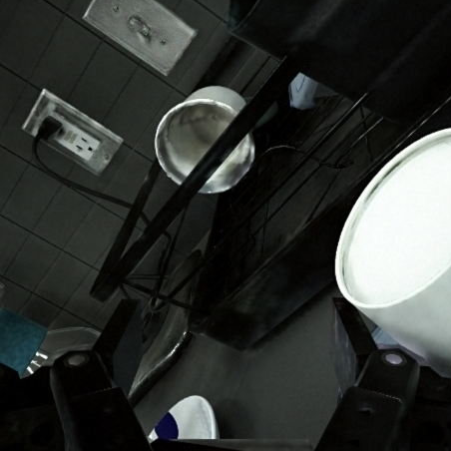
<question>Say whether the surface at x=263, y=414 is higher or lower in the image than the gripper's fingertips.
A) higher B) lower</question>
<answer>B</answer>
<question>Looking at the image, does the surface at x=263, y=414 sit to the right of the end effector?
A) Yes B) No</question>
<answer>A</answer>
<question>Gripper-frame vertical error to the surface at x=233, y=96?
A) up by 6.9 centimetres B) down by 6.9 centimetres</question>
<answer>A</answer>
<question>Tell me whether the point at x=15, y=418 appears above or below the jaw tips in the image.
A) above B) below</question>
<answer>B</answer>
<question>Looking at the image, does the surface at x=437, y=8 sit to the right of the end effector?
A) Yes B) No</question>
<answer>A</answer>
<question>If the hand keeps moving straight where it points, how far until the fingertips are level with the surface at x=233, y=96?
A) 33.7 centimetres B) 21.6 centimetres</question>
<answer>A</answer>
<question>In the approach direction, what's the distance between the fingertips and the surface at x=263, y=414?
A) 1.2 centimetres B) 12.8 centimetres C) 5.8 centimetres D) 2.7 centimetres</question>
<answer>B</answer>
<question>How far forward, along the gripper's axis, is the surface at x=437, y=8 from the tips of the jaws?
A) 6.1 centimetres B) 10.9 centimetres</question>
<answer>A</answer>
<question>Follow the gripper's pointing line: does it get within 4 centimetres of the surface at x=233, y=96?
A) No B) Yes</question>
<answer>A</answer>
